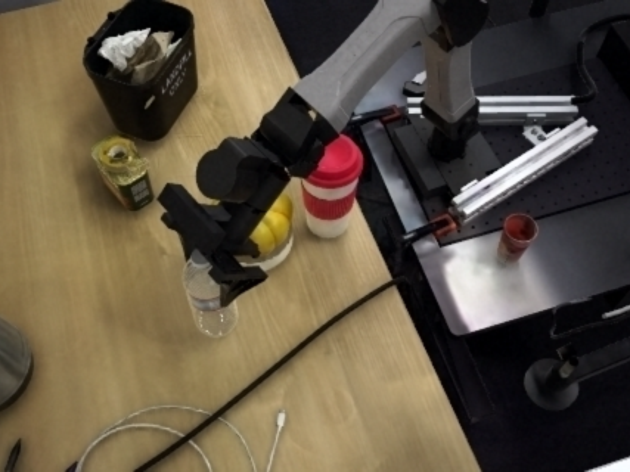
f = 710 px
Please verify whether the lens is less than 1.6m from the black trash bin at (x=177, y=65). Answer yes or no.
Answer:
yes
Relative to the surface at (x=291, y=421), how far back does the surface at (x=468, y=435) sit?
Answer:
~0.751m
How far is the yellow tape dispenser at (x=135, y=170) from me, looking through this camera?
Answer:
~1.084m
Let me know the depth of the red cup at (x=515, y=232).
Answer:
~1.142m
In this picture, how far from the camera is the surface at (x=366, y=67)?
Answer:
~0.813m
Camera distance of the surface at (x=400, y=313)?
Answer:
~1.071m
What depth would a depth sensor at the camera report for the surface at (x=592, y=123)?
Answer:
~1.293m
